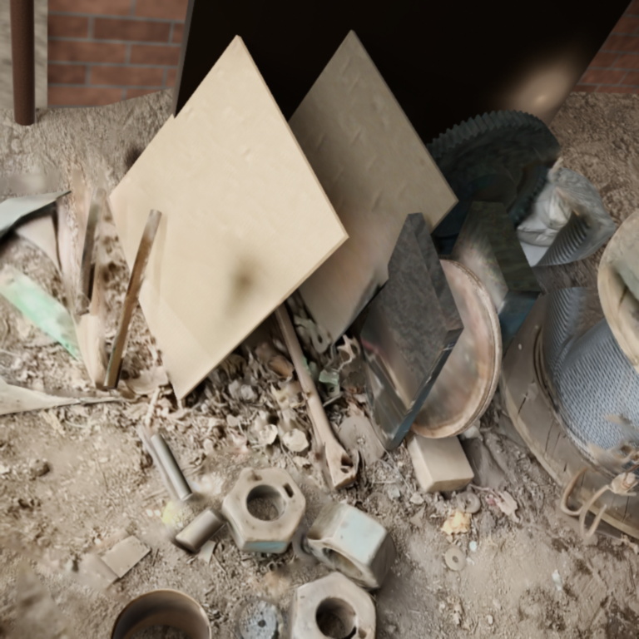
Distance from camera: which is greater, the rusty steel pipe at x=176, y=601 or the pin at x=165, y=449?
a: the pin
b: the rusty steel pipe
a: the pin
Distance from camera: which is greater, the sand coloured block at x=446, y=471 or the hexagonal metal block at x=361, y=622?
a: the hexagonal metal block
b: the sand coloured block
b: the sand coloured block
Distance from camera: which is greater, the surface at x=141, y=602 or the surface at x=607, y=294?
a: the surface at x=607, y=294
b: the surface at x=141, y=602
a: the surface at x=607, y=294
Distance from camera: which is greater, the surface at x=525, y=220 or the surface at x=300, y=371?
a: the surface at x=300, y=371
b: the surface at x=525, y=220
b: the surface at x=525, y=220
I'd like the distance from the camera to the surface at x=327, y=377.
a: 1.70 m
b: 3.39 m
a: 1.70 m
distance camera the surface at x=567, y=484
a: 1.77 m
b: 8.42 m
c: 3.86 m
a: 1.77 m
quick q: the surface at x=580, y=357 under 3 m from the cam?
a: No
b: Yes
b: Yes
